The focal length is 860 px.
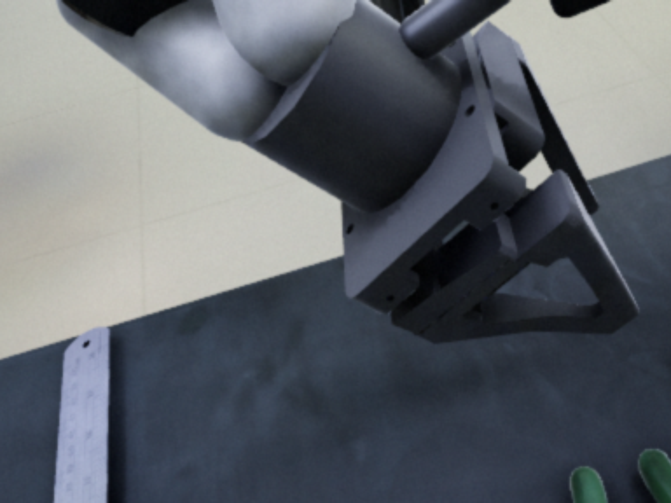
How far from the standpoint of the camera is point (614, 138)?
1.737 m

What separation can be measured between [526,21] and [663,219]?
1.815 m

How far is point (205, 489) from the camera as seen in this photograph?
376 mm

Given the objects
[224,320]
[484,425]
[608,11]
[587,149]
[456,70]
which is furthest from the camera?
[608,11]

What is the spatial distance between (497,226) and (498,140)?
2.8 cm

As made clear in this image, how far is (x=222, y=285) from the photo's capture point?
1.679m

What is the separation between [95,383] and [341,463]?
0.135 m

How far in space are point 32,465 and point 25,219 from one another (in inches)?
66.15

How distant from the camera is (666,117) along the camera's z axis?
1.748 metres

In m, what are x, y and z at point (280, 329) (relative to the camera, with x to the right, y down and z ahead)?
(-0.028, 0.039, 0.434)

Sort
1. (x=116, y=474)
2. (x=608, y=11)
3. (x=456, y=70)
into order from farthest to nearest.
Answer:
(x=608, y=11), (x=116, y=474), (x=456, y=70)

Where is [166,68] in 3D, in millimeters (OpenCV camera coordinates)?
(-49, -53, 252)

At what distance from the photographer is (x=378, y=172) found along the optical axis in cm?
25.3

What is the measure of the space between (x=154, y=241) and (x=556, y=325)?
1596 mm

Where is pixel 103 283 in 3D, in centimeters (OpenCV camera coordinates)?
(-46.8, 6.5, 176.0)

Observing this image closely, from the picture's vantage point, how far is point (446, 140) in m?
0.253

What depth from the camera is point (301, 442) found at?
1.254 ft

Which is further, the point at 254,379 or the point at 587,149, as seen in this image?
the point at 587,149

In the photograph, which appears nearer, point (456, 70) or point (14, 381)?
point (456, 70)

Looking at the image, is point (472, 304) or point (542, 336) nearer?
point (472, 304)

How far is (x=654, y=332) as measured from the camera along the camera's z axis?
382 millimetres

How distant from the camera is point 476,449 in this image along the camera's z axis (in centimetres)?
36.0

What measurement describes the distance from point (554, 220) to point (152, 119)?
202.5 centimetres
